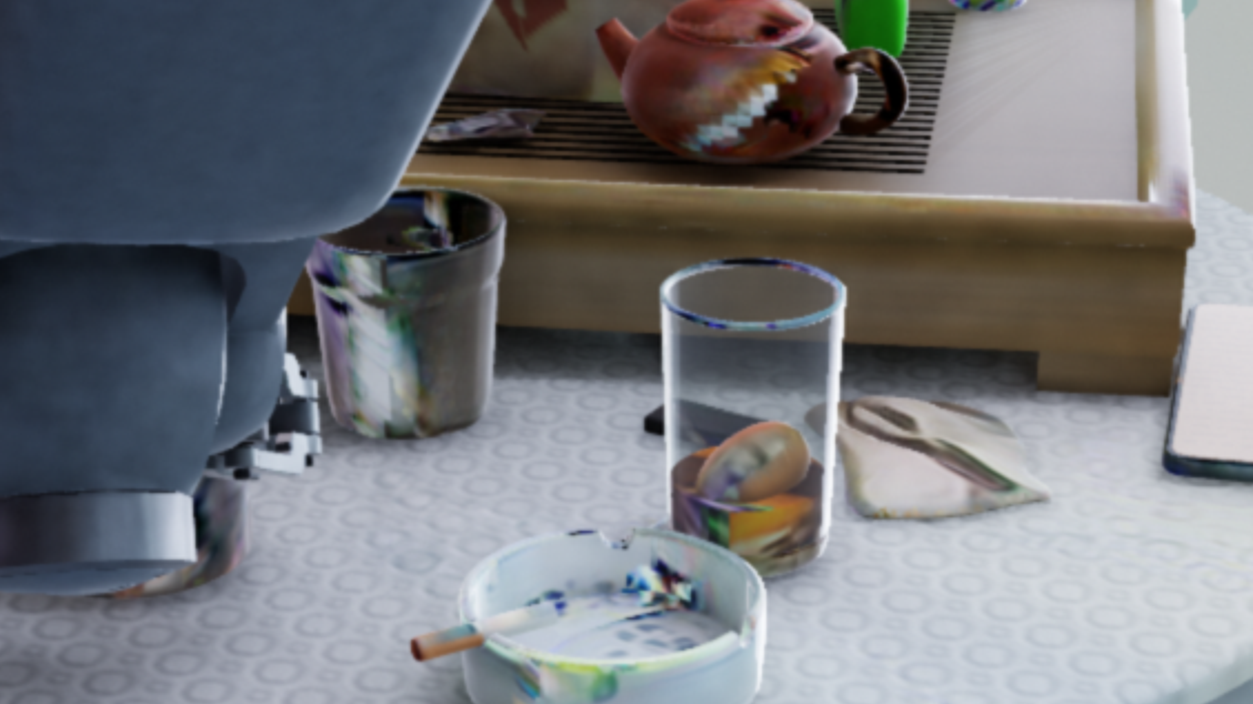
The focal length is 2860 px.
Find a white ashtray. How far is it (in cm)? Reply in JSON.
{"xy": [676, 609], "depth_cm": 87.4}
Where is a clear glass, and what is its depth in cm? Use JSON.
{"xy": [752, 318], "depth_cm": 92.2}
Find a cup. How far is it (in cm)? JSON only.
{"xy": [405, 285], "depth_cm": 97.5}
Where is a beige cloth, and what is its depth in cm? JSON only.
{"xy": [898, 449], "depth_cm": 97.0}
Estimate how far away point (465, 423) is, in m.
1.015
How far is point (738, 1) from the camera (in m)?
1.055
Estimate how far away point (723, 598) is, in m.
0.865
